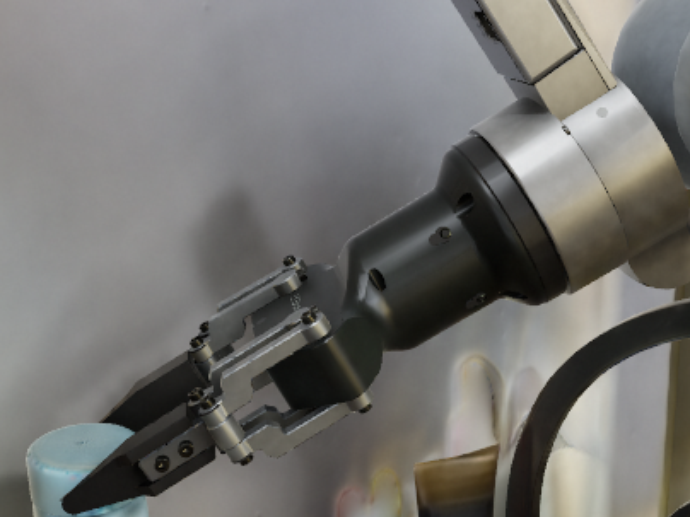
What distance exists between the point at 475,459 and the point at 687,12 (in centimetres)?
35.0

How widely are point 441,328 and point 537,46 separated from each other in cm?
10.7

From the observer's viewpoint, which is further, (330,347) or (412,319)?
(412,319)

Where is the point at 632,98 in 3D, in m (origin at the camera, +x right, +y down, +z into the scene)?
(0.101, -0.056, 0.353)

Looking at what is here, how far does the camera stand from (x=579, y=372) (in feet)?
2.306

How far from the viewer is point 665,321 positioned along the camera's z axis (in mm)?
656

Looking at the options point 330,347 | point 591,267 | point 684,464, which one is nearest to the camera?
point 330,347

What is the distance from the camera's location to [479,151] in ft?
1.186

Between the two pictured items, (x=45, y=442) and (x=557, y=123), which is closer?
(x=557, y=123)

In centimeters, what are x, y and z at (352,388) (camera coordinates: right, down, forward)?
(0.3, 4.5, 34.2)

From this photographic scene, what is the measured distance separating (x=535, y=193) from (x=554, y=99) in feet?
0.116

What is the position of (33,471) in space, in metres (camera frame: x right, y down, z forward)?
(-0.116, 0.079, 0.369)

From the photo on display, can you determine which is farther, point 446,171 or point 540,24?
point 446,171

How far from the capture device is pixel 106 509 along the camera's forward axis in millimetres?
370

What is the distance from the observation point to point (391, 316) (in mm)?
361

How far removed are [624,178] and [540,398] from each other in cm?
40.1

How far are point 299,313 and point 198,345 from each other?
0.070m

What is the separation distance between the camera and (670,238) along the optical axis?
15.00 inches

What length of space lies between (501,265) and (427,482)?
0.292 meters

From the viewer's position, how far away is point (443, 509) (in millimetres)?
619

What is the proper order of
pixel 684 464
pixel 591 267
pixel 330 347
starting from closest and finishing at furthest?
pixel 330 347 < pixel 591 267 < pixel 684 464

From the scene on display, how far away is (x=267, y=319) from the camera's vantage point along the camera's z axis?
15.29 inches

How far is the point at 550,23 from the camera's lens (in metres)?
0.346
